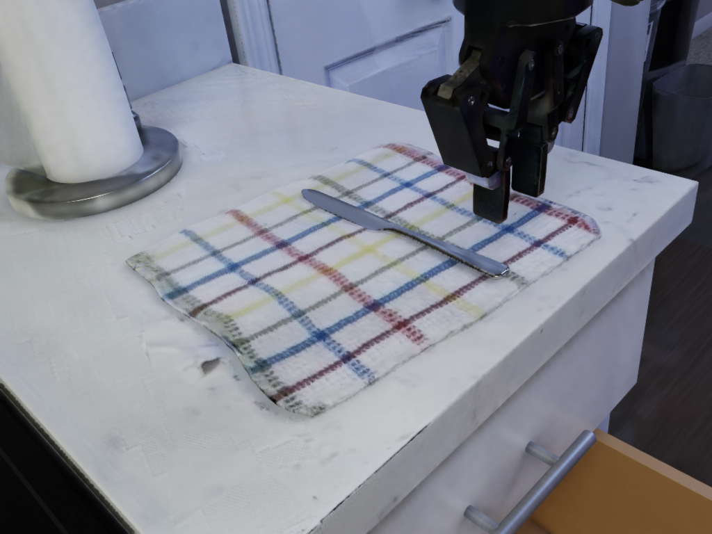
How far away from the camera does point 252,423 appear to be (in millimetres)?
410

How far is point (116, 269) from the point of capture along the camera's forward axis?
1.855 feet

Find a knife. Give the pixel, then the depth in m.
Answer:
(473, 260), 0.505 m

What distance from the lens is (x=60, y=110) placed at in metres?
0.624

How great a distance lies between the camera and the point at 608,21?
168.3 centimetres

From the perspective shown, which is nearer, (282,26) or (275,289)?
(275,289)

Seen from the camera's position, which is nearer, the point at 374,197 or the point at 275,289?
the point at 275,289

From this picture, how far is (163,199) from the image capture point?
0.656 m

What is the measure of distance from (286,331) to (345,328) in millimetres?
39

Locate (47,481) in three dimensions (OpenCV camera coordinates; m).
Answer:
(-0.170, 0.118, 0.393)

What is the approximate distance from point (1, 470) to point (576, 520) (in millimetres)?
603

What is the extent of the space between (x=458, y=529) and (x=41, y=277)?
0.375 m

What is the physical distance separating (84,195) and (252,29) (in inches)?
17.78

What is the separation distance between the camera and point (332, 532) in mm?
360

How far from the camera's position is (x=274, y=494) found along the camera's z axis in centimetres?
36.7

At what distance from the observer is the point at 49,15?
58.6cm

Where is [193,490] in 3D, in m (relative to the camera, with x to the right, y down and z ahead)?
(-0.085, 0.118, 0.375)

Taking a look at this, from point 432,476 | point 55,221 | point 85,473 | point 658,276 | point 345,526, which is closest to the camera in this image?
point 345,526
